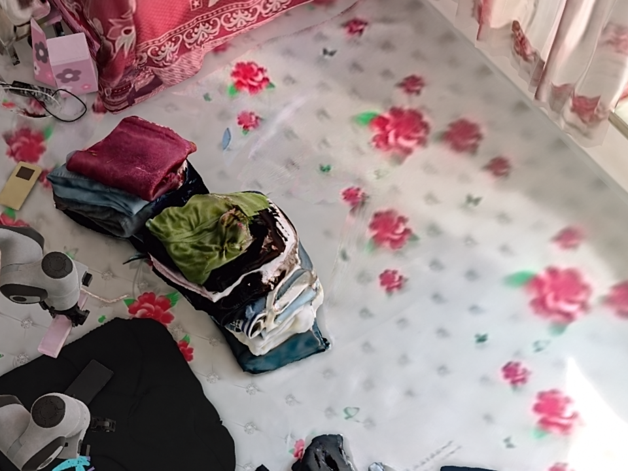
1. please estimate depth for the long pink box seen at (64, 325)
Tell me briefly.
2.76 meters or so.
2. Which is more close to camera, the point at (12, 86) or the maroon garment seen at (150, 147)? Tell me briefly.
Should be the maroon garment seen at (150, 147).
3. How far does the dark rectangular block seen at (84, 389) lie from the point of view of this shot? Tell me briefly.
Around 2.81 meters.
4. Work out how far the green garment seen at (186, 241) is from the camera's viewpoint. Tell me briefly.
Approximately 2.79 meters.
5. What is the distance between the camera and the point at (83, 216)? Tell me briefly.
Approximately 3.09 meters.
6. The point at (48, 468) is how far from the camera? Answer in a sentence.
The point at (48, 468) sits about 2.71 meters away.
